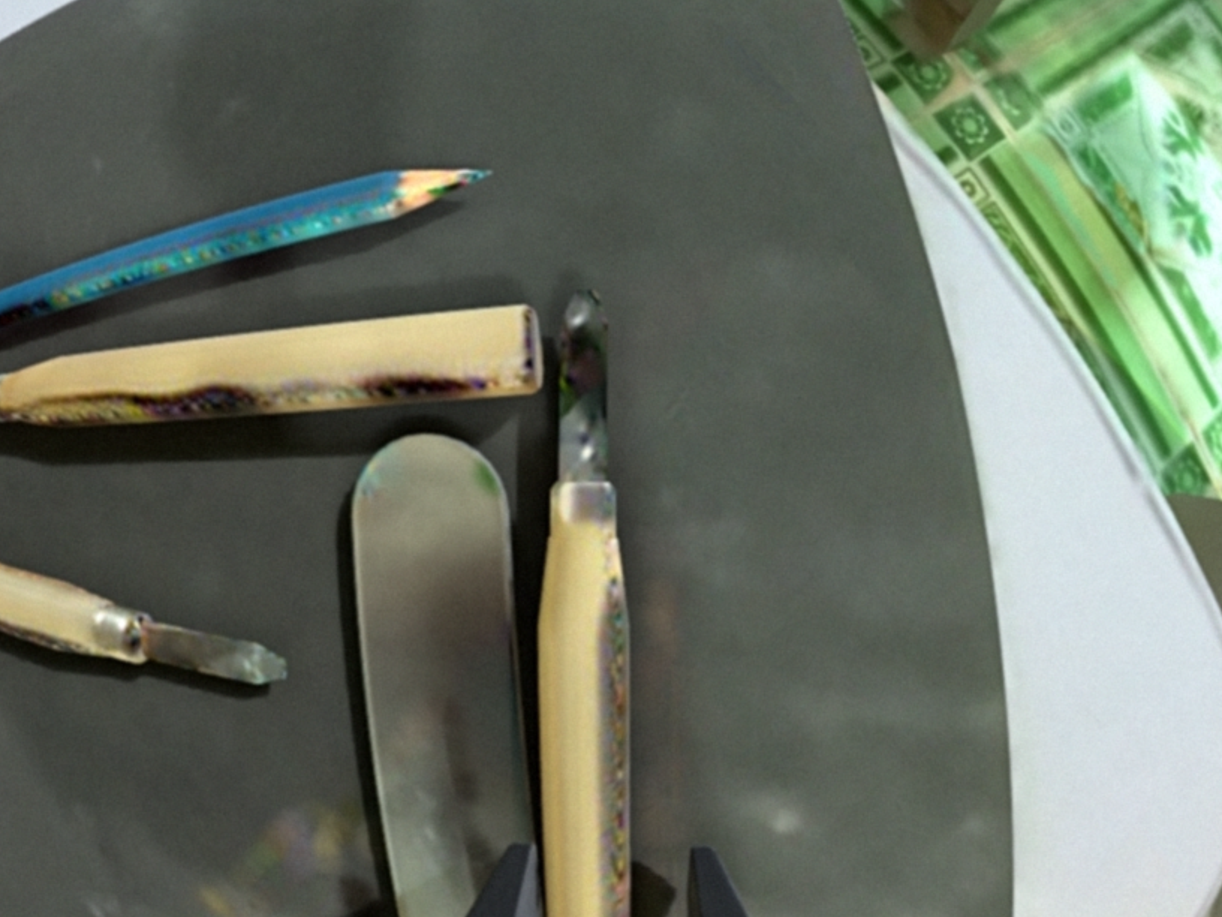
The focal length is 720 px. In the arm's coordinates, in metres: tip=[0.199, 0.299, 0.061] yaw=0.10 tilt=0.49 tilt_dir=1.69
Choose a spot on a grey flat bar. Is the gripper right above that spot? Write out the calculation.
Grey flat bar: pixel (461, 513)
Spot straight below the gripper: (613, 851)
Offset right in the picture: about -0.022 m
Offset up in the picture: about 0.054 m
Picture right, in the arm's axes = (cos(yaw), sin(yaw)) = (cos(0.10), sin(0.10)) = (0.995, 0.100)
Picture up, in the arm's axes = (-sin(yaw), cos(yaw)) = (-0.100, 0.995)
Move = offset right * picture right + offset up * picture up = -0.022 * (0.995, 0.100) + 0.054 * (-0.100, 0.995) = (-0.027, 0.052) m
New position = tip + move = (0.199, 0.299) + (-0.027, 0.052) = (0.172, 0.351) m
Length of the move = sqrt((-0.027)^2 + 0.052^2) = 0.059 m
Lined up (within 0.02 m)? 0.059 >= 0.02, so no
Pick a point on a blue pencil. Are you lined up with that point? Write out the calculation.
Blue pencil: pixel (172, 259)
Spot straight below the gripper: (613, 851)
Offset right in the picture: about -0.075 m
Offset up in the picture: about 0.094 m
Picture right, in the arm's axes = (cos(yaw), sin(yaw)) = (cos(0.10), sin(0.10)) = (0.995, 0.100)
Picture up, in the arm's axes = (-sin(yaw), cos(yaw)) = (-0.100, 0.995)
Move = offset right * picture right + offset up * picture up = -0.075 * (0.995, 0.100) + 0.094 * (-0.100, 0.995) = (-0.084, 0.086) m
New position = tip + move = (0.199, 0.299) + (-0.084, 0.086) = (0.115, 0.385) m
Length of the move = sqrt((-0.084)^2 + 0.086^2) = 0.120 m
Lined up (within 0.02 m)? 0.120 >= 0.02, so no
